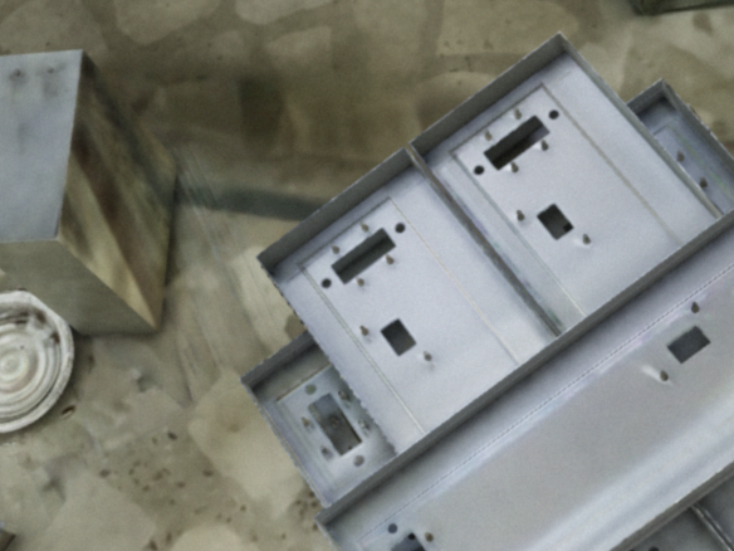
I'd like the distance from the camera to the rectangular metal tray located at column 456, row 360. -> 1.19 m
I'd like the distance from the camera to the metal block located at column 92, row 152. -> 1.26 m
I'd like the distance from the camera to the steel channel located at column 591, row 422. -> 1.12 m
